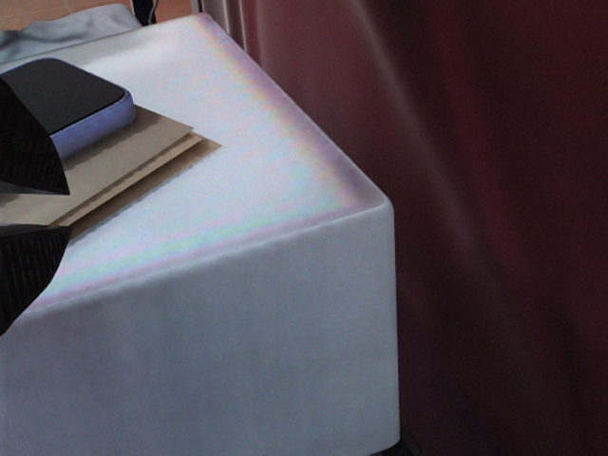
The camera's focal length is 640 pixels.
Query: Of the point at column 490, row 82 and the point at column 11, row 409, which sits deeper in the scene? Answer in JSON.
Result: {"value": "point at column 490, row 82"}
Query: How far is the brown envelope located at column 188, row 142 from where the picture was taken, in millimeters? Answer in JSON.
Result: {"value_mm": 271}
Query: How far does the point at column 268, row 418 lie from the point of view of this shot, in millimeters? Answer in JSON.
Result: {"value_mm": 279}
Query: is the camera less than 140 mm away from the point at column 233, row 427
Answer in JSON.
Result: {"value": false}
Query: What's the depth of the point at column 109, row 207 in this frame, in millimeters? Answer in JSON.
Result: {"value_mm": 247}
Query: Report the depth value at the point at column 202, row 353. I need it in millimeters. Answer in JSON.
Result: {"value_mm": 244}
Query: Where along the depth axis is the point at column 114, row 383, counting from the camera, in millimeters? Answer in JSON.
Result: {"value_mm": 236}
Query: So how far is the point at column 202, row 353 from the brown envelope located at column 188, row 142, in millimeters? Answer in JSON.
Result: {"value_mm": 90}
